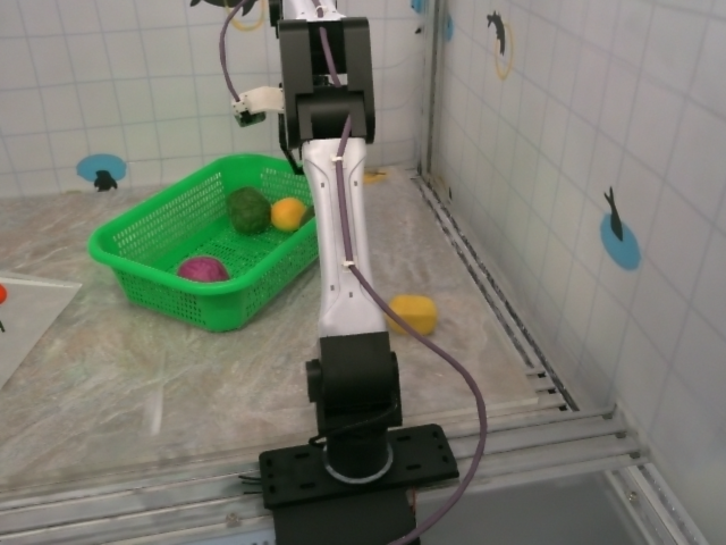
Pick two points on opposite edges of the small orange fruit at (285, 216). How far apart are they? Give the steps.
Real span ≈ 5.6 cm
Edge pixels: (280, 229), (293, 197)
Span in pixels = √((293 − 280)² + (229 − 197)²) = 35 px
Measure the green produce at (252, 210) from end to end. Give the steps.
Real span ≈ 7.6 cm
Edge pixels: (226, 210), (271, 210)
Span in pixels = 271 − 226 = 45 px
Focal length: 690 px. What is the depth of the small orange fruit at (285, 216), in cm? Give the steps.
Distance = focal length × real span / span in pixels = 690 × 5.6 / 35 = 110.4 cm
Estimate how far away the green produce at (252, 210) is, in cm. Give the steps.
Distance = focal length × real span / span in pixels = 690 × 7.6 / 45 = 116.5 cm
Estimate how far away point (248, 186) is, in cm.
115.2
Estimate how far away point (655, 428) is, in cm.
74.0
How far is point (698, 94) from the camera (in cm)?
61.4
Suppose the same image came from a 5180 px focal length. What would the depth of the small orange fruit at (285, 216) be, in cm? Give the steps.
Distance = focal length × real span / span in pixels = 5180 × 5.6 / 35 = 828.8 cm
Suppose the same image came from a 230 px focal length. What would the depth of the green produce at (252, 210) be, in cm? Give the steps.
Distance = focal length × real span / span in pixels = 230 × 7.6 / 45 = 38.8 cm
